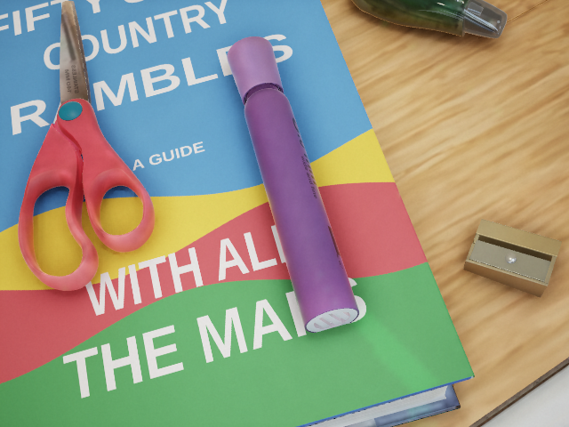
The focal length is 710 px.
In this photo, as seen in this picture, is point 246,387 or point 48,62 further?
point 48,62

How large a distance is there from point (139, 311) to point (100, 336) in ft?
0.049

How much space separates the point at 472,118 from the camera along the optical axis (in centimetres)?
30.9

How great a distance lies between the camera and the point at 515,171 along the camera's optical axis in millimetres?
294

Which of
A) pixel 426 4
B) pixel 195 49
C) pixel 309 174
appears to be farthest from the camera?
pixel 426 4

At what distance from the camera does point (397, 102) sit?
0.317 metres

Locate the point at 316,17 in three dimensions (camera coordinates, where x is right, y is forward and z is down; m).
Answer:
(0.013, 0.297, -0.081)

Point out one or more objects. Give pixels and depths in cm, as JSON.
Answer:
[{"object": "pencil sharpener", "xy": [526, 253], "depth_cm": 26.9}, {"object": "purple marker", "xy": [273, 137], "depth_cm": 25.1}, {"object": "red scissors", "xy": [60, 169], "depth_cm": 26.2}]

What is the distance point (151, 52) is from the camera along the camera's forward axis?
297mm

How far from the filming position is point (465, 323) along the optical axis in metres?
0.264

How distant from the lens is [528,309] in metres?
0.265

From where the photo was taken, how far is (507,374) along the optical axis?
25.4 centimetres

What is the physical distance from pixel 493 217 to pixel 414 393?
3.77 inches

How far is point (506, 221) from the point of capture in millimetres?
283

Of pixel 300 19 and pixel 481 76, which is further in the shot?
pixel 481 76

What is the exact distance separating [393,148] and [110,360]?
0.147m

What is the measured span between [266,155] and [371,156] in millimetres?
40

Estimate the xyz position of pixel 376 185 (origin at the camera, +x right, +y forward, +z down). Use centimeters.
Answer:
(3.3, 25.4, -1.0)
